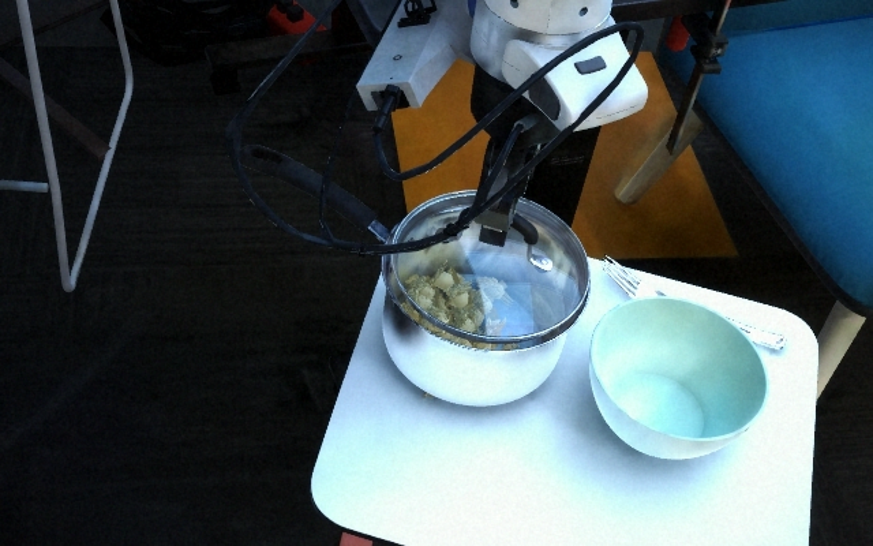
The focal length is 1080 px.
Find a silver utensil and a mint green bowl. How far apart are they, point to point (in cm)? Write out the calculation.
Silver utensil: pixel (640, 292), depth ≈ 103.6 cm
Mint green bowl: pixel (639, 354), depth ≈ 96.2 cm
Gap across the image ≈ 5.6 cm
Depth gap = 103.6 - 96.2 = 7.4 cm
Distance = sqrt(gap across the image^2 + depth gap^2) = sqrt(5.6^2 + 7.4^2) = 9.3 cm
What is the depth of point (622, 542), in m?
0.86
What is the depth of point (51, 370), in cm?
164.1
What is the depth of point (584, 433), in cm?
92.2
